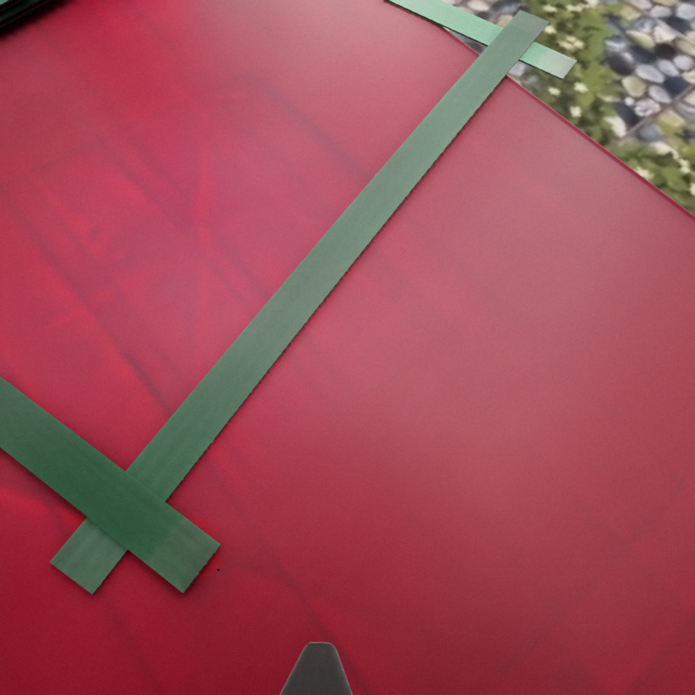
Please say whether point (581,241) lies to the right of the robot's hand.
yep
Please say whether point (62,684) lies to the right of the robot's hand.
nope
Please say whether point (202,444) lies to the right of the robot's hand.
nope
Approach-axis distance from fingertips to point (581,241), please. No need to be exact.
15 cm
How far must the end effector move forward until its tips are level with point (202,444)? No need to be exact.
8 cm
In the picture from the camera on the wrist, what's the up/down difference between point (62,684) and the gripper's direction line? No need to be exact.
down 4 cm
